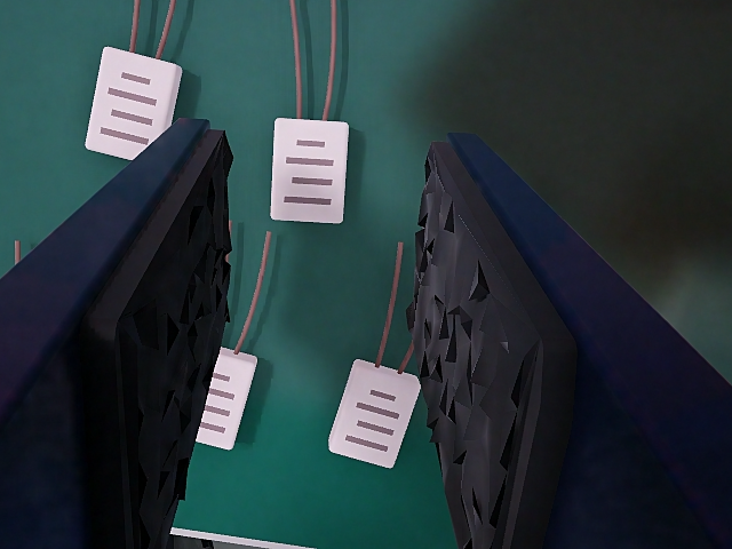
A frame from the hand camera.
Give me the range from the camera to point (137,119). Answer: About 10.5cm
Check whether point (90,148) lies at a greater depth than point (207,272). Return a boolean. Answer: True
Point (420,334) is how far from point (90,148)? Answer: About 5.5cm
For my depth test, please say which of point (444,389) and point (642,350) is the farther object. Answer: Point (444,389)
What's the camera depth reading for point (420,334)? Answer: About 8.7cm
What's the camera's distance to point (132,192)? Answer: About 6.0cm
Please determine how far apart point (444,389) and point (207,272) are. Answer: About 2.6cm
